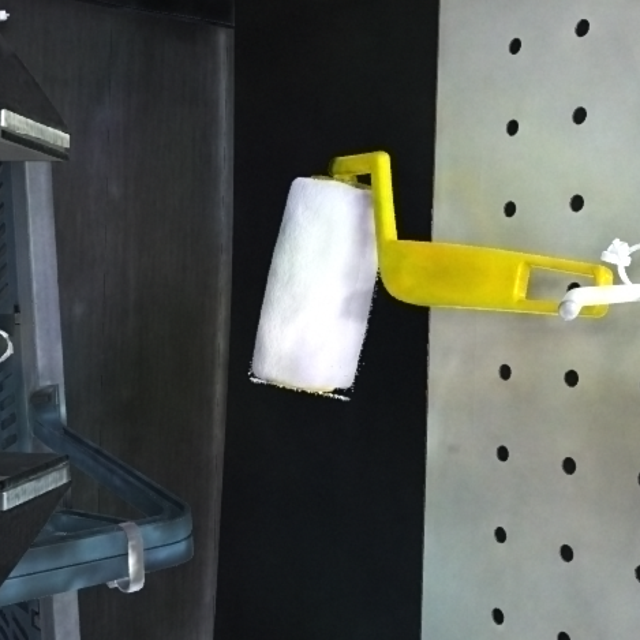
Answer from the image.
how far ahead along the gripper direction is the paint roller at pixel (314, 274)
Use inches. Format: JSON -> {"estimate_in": 6.4}
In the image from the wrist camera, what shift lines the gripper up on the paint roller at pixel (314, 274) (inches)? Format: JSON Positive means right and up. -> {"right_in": 0.8, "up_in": 0.4}
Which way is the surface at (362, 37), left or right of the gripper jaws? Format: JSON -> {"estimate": "right"}
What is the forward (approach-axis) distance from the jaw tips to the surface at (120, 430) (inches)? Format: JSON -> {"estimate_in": 13.7}
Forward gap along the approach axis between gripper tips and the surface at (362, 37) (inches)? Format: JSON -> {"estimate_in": 12.3}
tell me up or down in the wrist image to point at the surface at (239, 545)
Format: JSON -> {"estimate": "down"}
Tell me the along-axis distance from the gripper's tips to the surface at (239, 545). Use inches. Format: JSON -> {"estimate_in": 14.9}
